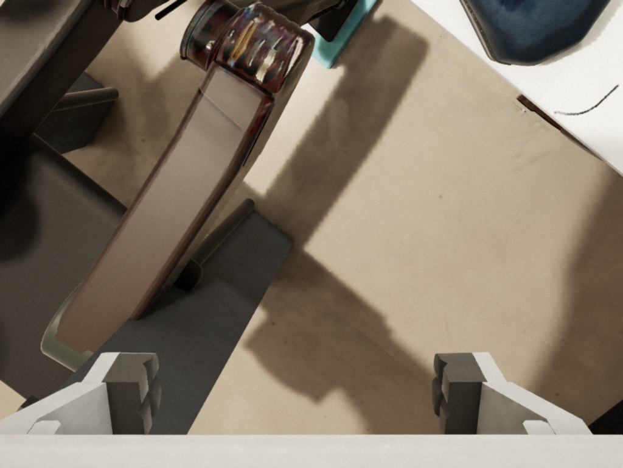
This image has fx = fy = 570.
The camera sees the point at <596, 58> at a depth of 15.5 inches.
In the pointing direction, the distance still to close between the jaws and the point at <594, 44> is 10.7 inches.
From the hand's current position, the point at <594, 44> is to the right.
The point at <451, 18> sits 12.7 inches from the gripper's fingertips.
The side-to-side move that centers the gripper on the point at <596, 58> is 8.0 inches to the right.
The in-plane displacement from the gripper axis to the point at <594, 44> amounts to 7.9 inches to the right and 3.5 inches up.
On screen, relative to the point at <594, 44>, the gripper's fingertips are lower.
